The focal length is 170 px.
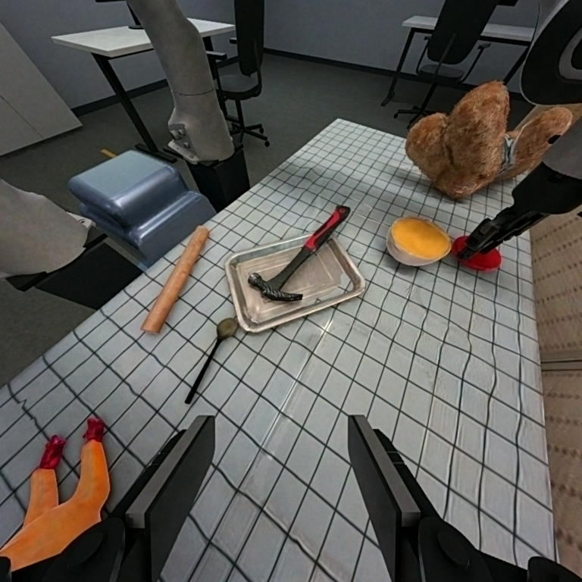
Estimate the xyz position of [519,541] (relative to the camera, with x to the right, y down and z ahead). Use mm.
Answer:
(261, 286, 194)

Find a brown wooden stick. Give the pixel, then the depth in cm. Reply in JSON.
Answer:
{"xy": [154, 315], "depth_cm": 28.5}

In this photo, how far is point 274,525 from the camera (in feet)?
0.65

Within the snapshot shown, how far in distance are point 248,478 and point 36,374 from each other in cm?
35.7

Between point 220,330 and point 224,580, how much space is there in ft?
0.88

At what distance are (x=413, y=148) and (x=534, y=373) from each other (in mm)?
535

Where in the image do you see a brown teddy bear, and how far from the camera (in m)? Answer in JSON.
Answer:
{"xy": [485, 159], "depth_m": 0.386}

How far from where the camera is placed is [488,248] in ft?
1.18

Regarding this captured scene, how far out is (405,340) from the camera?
11.69 inches

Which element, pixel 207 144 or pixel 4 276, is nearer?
pixel 4 276

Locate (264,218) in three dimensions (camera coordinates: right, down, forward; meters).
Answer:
(-0.066, -0.183, 0.431)

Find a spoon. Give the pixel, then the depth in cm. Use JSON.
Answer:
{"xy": [226, 324], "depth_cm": 29.0}

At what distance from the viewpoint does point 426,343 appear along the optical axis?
0.29 metres

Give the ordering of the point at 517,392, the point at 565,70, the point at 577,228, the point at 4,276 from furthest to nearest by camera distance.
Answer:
the point at 577,228
the point at 4,276
the point at 517,392
the point at 565,70

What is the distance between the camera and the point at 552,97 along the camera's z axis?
18.5cm

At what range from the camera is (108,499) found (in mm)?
204

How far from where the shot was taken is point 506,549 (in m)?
0.19

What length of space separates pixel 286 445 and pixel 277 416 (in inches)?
1.35

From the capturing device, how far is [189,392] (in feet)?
0.82

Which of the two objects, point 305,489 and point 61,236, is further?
point 61,236
